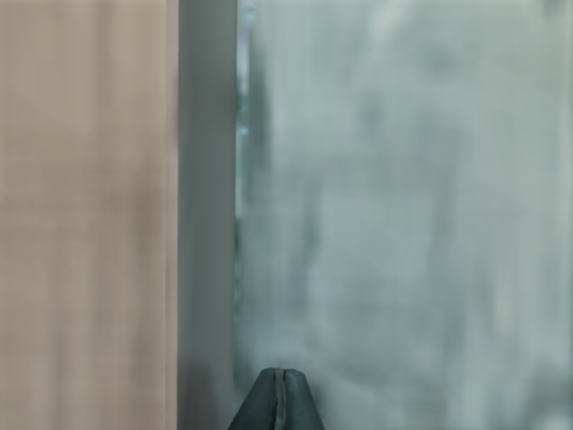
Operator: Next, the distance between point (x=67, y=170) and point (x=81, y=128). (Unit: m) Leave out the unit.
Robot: 0.006
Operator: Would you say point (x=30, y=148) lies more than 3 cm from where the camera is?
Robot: Yes.
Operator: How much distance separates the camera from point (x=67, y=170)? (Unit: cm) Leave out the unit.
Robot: 7.3
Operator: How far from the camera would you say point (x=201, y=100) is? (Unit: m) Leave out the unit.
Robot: 0.080
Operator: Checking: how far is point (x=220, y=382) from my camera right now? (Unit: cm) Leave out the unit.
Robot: 9.3
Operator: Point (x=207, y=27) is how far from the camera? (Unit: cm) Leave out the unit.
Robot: 8.1
